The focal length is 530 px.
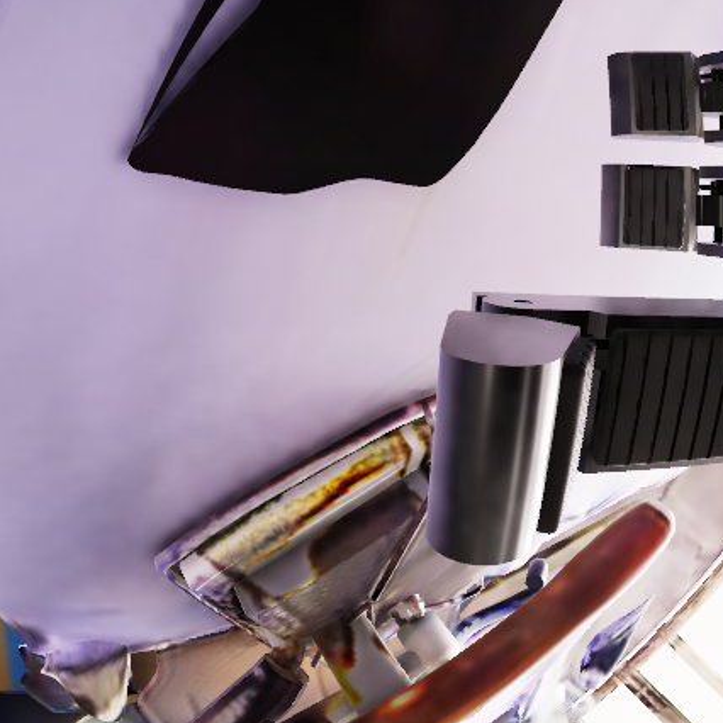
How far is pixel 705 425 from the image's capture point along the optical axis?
68 millimetres

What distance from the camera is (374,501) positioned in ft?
0.729

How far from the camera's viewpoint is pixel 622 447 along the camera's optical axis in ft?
0.229

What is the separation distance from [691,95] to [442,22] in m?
0.081

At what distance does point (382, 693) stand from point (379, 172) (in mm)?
214

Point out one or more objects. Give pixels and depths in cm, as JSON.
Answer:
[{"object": "iron", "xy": [279, 574], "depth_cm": 21.1}]

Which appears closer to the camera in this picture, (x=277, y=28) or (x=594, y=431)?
(x=594, y=431)

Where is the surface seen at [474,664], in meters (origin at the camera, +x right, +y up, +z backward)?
(0.046, -0.132, -0.198)

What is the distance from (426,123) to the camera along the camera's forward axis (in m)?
0.158

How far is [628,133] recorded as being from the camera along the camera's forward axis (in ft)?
0.371

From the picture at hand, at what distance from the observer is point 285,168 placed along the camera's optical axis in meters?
0.145

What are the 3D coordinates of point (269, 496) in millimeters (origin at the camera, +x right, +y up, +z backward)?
(-38, -57, -213)

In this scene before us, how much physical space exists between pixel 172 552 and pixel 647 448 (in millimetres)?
199

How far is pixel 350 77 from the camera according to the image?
0.451 feet

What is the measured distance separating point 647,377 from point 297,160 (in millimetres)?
117

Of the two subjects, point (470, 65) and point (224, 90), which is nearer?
point (224, 90)

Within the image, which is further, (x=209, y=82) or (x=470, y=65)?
(x=470, y=65)

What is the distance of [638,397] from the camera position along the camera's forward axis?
6.8cm
